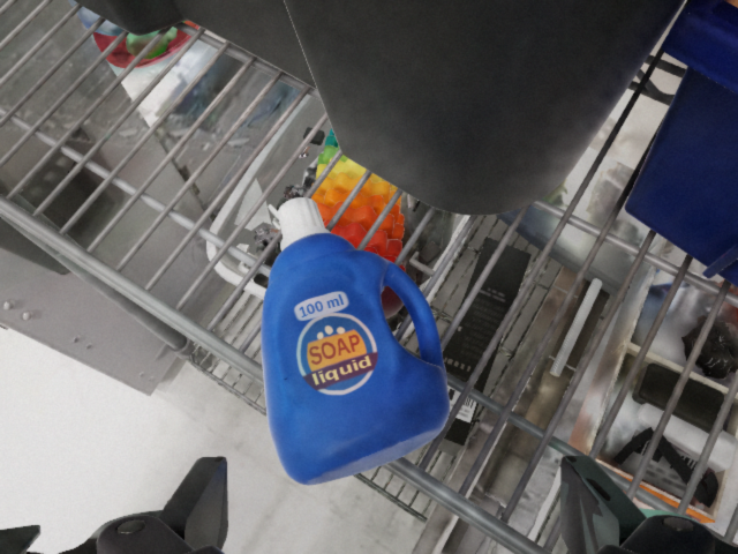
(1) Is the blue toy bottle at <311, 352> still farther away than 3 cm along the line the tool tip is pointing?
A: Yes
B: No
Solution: A
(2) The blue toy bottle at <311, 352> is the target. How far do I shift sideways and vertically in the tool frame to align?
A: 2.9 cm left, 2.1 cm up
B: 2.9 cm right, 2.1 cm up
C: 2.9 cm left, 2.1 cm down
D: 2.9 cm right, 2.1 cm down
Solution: A
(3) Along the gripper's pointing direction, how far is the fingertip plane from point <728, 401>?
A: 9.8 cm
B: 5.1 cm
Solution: A
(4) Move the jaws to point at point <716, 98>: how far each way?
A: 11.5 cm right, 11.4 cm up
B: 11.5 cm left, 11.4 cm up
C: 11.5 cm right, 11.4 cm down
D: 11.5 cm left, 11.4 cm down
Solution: A
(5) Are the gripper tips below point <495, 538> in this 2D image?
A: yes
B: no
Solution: B
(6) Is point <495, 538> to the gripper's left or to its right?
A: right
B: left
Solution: A
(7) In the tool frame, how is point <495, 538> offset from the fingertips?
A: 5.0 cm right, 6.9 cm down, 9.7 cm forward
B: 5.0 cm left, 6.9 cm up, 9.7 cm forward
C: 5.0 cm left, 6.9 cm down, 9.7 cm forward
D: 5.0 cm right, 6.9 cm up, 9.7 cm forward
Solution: A
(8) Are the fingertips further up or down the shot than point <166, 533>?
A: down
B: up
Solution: B
